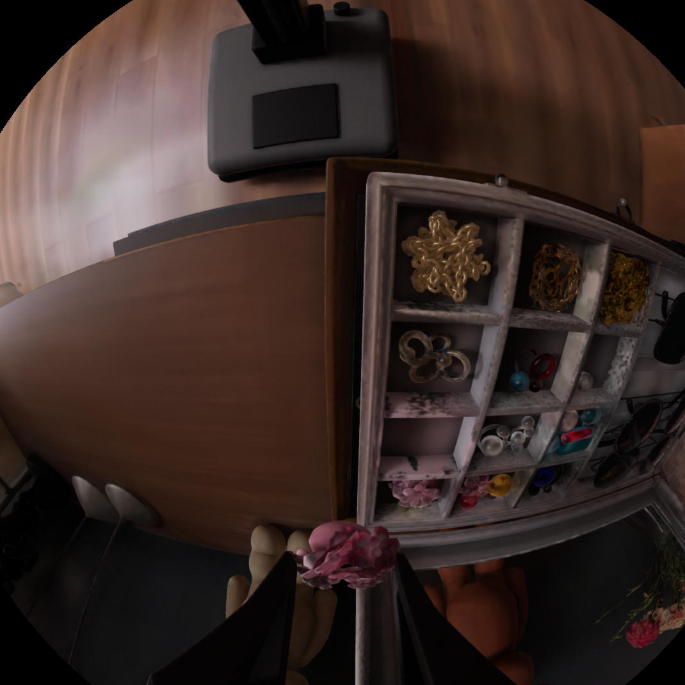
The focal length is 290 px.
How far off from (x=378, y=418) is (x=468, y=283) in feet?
0.238

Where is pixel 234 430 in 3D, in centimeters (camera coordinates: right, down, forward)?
(-9.0, 7.1, 22.1)

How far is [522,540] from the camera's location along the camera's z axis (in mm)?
151

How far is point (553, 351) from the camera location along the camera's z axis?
0.127 metres

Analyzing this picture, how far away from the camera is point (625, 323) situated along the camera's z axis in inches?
4.40

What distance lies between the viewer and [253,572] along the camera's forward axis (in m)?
0.234

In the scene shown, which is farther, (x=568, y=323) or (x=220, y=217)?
(x=220, y=217)

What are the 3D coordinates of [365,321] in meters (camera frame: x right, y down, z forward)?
(0.009, -0.008, 0.109)

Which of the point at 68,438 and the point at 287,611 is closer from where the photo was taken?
the point at 287,611

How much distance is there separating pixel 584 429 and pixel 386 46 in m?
0.829

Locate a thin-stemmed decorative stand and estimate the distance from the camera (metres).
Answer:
(137, 511), 0.286 metres

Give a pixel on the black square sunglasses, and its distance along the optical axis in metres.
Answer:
[672, 339], 0.095 metres

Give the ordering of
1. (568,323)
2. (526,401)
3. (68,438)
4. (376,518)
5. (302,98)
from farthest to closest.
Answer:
(302,98)
(68,438)
(376,518)
(526,401)
(568,323)

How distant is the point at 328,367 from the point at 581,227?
135 mm

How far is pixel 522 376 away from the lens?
125 millimetres

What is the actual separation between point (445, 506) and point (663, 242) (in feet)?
0.755

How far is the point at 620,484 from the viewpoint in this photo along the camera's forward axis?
0.506 feet

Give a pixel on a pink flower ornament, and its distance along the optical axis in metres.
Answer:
[360,549], 0.087 metres

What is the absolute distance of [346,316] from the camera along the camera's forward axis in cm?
13.1

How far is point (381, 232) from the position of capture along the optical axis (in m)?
0.098
